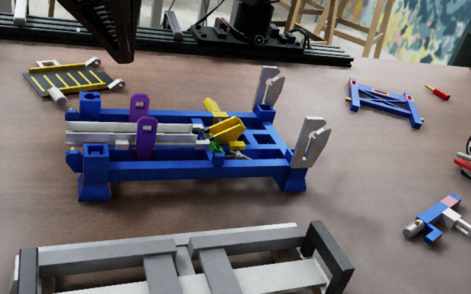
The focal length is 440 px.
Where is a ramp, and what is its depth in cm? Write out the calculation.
Location: (62, 79)
Edge pixels: (30, 84), (111, 78)
Span in pixels = √((111 − 30)² + (84 − 78)²) = 81 px
Physical span ≈ 10.0 cm
Distance = focal length × physical span ÷ span in pixels = 440 × 10.0 ÷ 81 = 54.3 cm
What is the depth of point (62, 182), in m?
0.397
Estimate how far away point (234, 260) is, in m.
0.362
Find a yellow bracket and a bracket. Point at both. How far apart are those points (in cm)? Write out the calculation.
Yellow bracket: pixel (213, 133), depth ≈ 46.8 cm
Bracket: pixel (143, 147), depth ≈ 41.2 cm
Difference in the image plane ≈ 6.5 cm
Depth difference = 46.8 − 41.2 = 5.6 cm
Straight-line distance = √(difference in the image plane² + depth difference²) = √(6.5² + 5.6²) = 8.6 cm
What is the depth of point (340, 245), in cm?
40.6
